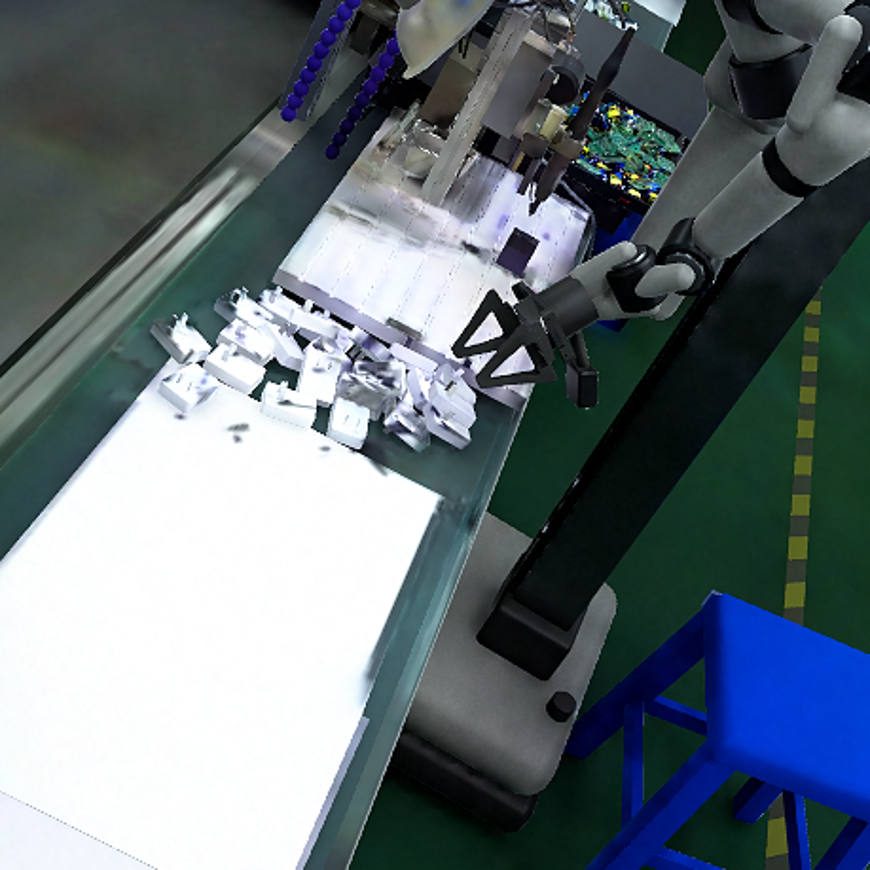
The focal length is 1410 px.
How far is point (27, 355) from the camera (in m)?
1.312
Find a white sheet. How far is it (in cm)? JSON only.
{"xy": [245, 550], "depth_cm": 126.3}
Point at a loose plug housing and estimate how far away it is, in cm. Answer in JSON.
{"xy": [220, 368], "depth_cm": 141.1}
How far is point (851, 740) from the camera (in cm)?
196.4
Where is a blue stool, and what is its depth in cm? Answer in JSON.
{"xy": [834, 721], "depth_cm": 197.7}
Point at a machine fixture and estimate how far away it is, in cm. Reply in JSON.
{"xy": [518, 48], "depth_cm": 168.8}
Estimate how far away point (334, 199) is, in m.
1.710
